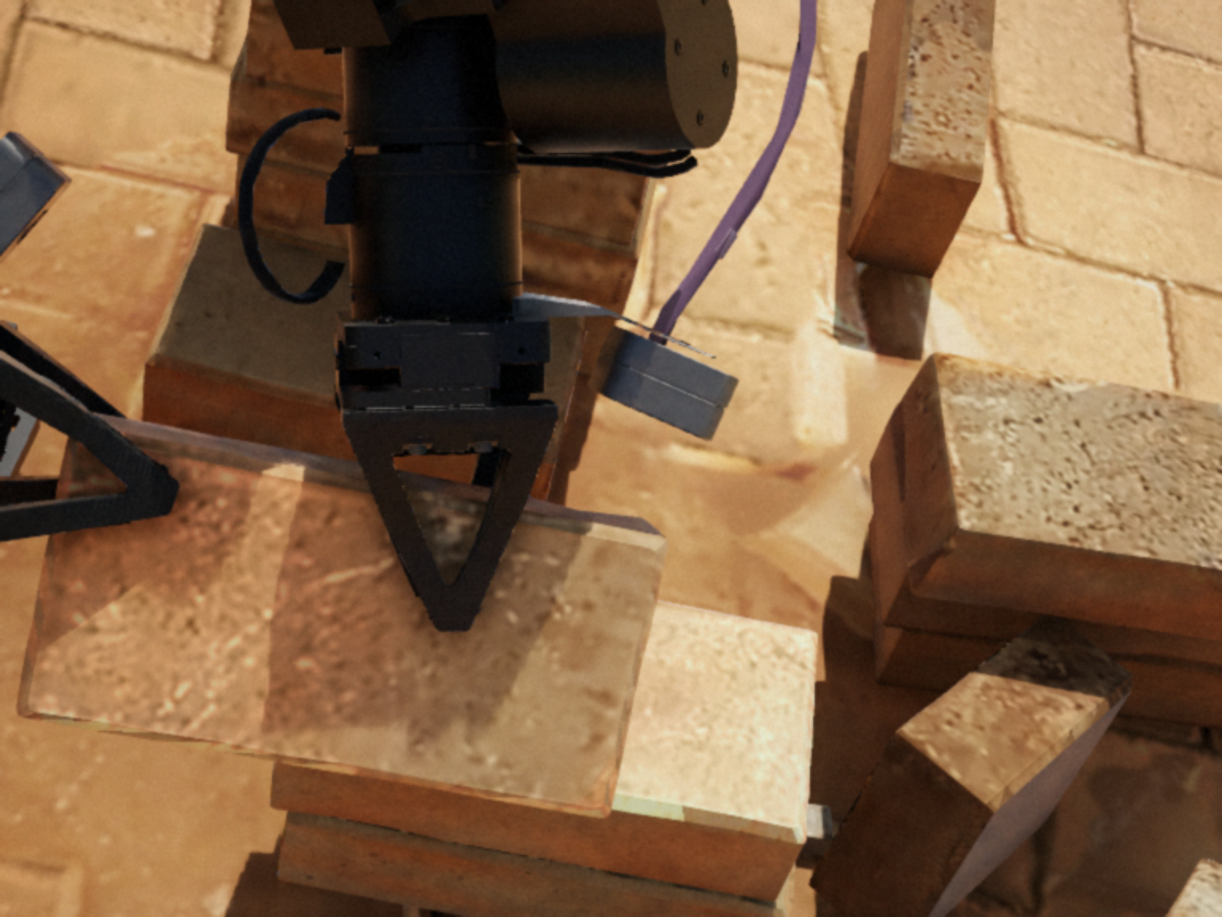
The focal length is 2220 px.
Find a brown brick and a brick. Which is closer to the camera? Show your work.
Brown brick: pixel (980, 526), depth ~ 91.5 cm
Brick: pixel (920, 204), depth ~ 118.3 cm
Compare the depths: 91.5 < 118.3
Answer: brown brick
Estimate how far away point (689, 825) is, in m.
0.82
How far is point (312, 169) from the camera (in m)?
1.05
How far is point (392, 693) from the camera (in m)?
0.73
